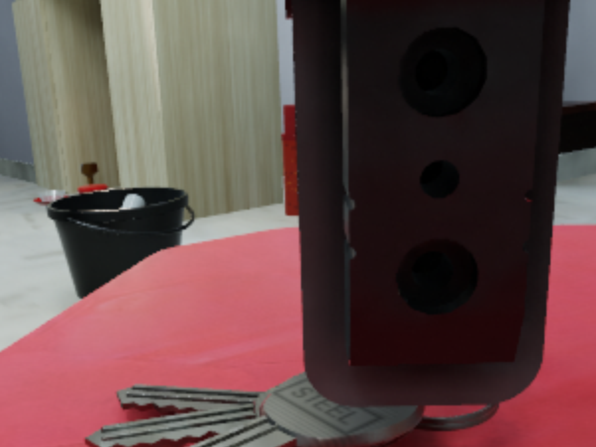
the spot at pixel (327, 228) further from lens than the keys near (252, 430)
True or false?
false
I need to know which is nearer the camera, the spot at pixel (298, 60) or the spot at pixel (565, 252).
the spot at pixel (298, 60)
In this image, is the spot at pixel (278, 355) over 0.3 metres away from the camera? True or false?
false
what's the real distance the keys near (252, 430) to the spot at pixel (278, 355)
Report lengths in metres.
0.045 metres
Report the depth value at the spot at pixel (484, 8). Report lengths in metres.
0.059 metres
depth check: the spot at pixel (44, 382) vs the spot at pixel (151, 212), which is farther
the spot at pixel (151, 212)
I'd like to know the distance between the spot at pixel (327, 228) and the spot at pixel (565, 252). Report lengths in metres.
0.162 metres
